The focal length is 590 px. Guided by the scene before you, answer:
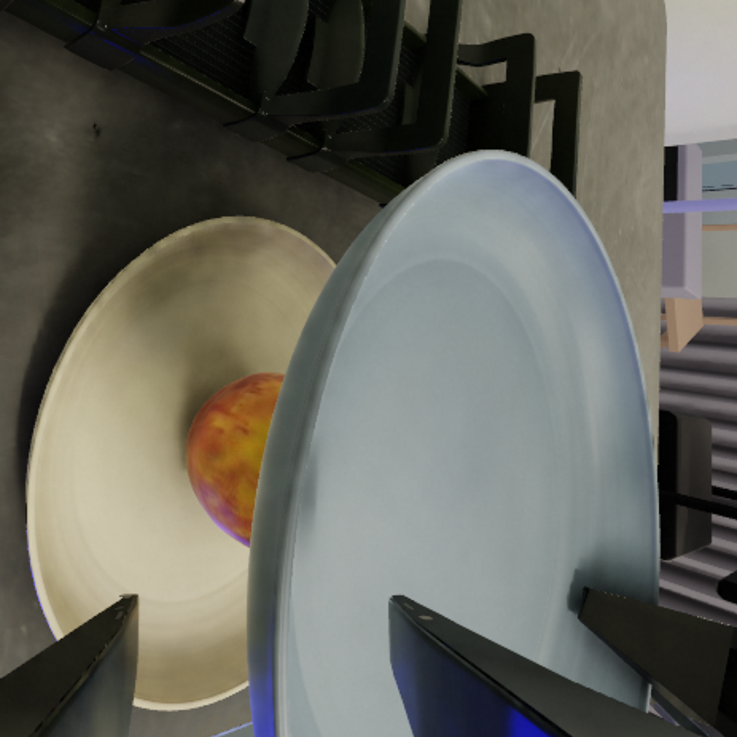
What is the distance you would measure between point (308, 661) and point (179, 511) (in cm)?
14.3

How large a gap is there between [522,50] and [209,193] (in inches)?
8.49

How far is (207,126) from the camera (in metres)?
0.255

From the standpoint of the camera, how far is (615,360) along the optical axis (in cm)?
25.2

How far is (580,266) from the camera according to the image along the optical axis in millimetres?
228

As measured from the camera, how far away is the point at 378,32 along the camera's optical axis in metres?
0.241

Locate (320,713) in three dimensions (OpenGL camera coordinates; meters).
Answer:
(-0.014, -0.069, -0.150)

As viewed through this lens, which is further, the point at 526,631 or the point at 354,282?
the point at 526,631

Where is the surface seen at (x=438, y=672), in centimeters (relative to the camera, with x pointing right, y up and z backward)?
(0.7, -4.0, -10.3)

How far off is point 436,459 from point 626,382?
102mm

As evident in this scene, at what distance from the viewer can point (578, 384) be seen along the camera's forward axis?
254 mm

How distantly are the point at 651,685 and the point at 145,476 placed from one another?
0.598 ft

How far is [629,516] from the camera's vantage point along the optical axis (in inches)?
10.37

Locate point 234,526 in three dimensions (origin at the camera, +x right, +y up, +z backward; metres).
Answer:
(-0.054, -0.055, -0.239)

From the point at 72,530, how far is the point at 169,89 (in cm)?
18.2

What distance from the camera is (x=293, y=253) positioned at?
0.289 meters

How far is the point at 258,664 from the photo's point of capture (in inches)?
4.27

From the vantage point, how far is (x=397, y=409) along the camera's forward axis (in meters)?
0.169

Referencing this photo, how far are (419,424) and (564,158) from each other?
0.971ft
